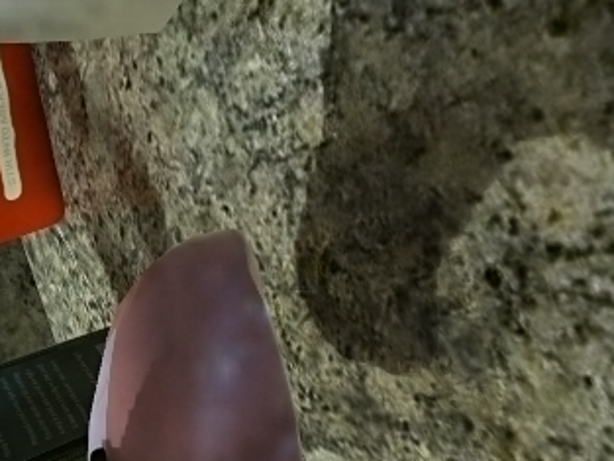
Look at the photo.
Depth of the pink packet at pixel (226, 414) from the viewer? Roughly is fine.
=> 11 cm
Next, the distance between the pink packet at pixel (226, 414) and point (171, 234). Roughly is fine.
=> 25 cm
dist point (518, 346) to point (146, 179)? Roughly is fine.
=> 22 cm
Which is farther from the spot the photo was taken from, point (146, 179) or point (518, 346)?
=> point (146, 179)
